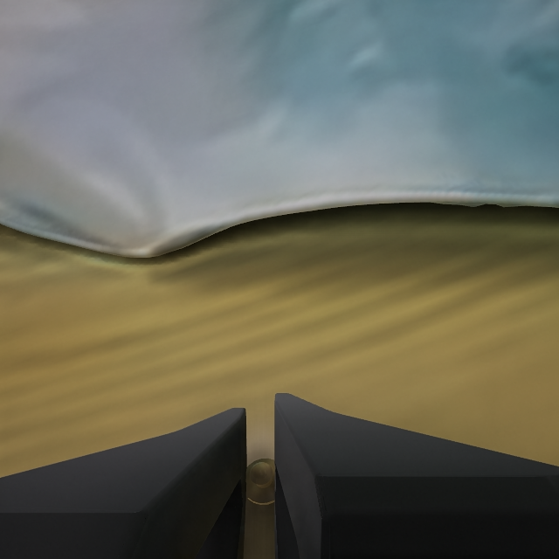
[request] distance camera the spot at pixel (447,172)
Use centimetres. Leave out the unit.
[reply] 15.2
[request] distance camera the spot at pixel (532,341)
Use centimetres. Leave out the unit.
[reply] 13.9
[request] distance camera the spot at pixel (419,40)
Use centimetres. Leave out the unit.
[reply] 16.5
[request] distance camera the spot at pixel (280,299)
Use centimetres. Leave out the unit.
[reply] 15.3
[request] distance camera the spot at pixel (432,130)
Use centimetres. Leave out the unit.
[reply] 15.7
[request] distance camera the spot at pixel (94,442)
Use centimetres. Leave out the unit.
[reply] 13.7
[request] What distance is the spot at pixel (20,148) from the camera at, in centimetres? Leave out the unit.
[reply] 17.6
